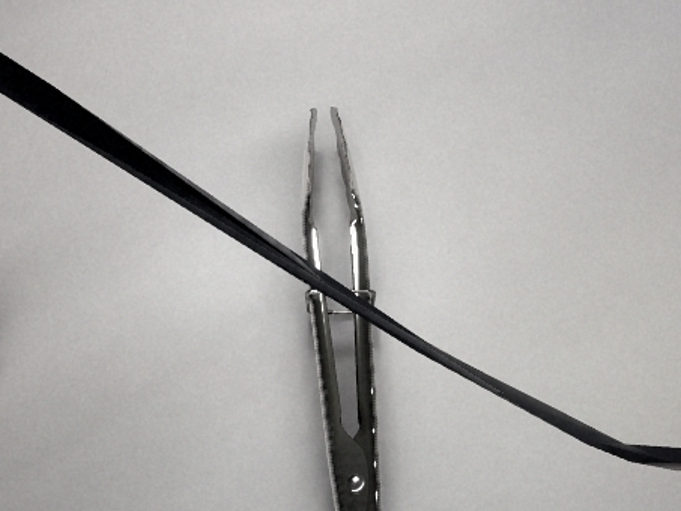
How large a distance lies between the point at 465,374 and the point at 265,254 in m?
0.024

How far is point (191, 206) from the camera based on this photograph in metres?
0.033

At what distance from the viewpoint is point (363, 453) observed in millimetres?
183

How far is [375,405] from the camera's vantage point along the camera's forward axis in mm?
194

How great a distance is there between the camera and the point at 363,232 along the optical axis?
0.236 m

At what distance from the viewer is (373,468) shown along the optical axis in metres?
0.181

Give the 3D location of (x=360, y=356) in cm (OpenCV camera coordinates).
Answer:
(0.8, 3.9, 20.3)

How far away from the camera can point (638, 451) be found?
65 mm

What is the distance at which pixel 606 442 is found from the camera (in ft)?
0.207

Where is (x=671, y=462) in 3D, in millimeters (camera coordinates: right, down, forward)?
(42, 26, 67)

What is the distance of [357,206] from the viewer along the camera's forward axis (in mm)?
239

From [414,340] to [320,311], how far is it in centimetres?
16.9

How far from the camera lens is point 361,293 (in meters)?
0.218

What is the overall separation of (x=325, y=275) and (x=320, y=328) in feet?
0.560

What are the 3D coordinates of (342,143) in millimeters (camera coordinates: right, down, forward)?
(1, -58, 280)
